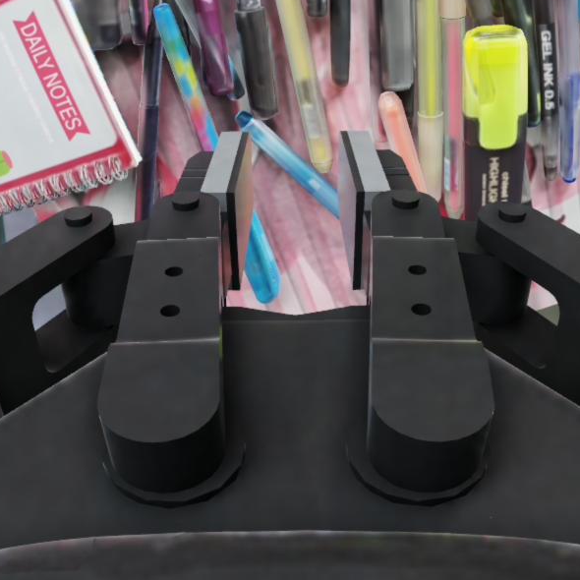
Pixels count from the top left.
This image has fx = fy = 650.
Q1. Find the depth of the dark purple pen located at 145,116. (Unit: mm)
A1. 269

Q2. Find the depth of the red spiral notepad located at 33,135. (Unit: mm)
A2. 273

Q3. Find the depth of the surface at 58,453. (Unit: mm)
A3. 66

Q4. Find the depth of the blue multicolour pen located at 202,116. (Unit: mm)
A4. 262

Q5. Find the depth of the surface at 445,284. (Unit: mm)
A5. 82

